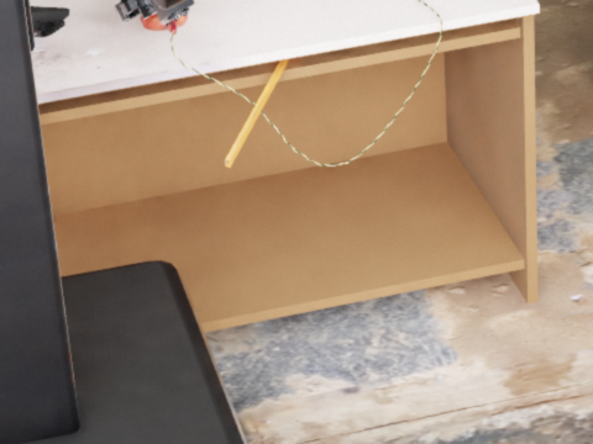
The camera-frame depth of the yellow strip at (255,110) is 3.52 meters.
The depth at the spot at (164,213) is 4.11 meters.
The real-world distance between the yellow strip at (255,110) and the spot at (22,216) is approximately 0.51 meters.
